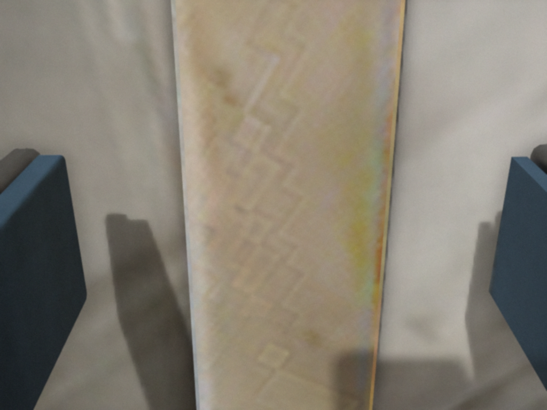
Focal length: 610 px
> Which sits in front relative to the camera, the spot at (419, 359) or the spot at (185, 144)?
The spot at (185, 144) is in front.
> What's the distance from my viewpoint to the spot at (14, 139)?
The camera is 3.9 inches from the spot at (14, 139).
> Let me know the depth of the spot at (201, 245).
It's roughly 3.7 inches from the lens.
> Which object has the greater depth, the spot at (67, 322) or the spot at (223, 387)?
The spot at (223, 387), by depth.
> Camera distance of the spot at (406, 58)?
I'd estimate 3.7 inches.
> What's the straight distance from the spot at (14, 139) over to the spot at (185, 144)?
Roughly 1.2 inches.
> How far does the spot at (201, 245) sit from the spot at (67, 322)?
About 0.9 inches.
